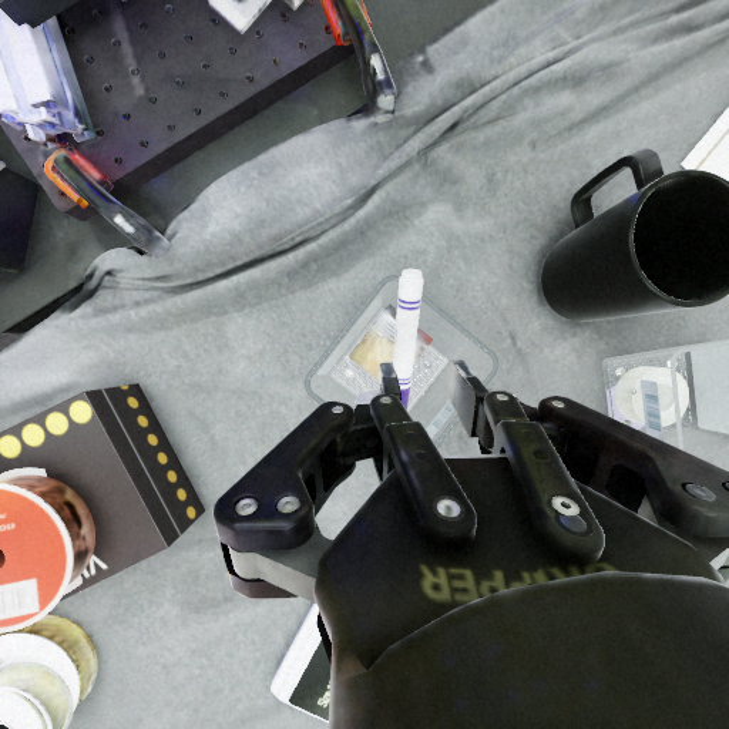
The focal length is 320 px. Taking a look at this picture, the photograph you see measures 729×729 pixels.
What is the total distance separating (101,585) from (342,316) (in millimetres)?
330

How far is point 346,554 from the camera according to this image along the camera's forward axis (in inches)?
2.67

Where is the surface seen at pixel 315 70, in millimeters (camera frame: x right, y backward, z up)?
(-43, -282, 256)

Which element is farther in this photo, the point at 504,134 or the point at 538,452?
the point at 504,134

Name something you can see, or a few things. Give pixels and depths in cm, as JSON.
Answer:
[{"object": "black mug", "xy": [688, 257], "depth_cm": 23.4}]

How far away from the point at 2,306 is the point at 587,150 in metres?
0.544

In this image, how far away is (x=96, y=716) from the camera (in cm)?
30.1

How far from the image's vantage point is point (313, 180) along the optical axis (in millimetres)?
269

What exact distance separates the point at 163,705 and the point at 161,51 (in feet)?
1.893

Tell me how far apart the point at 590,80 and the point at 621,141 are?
60 millimetres

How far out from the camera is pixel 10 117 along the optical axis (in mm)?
228

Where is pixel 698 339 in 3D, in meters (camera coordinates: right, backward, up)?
(0.319, -0.309, 0.024)

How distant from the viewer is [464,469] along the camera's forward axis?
3.59 inches

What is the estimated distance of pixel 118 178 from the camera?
0.877ft

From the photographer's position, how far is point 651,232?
25.3 cm

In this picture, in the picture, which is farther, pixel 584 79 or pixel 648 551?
pixel 584 79

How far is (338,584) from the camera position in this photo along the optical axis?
0.063 metres

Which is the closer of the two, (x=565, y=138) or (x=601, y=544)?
(x=601, y=544)
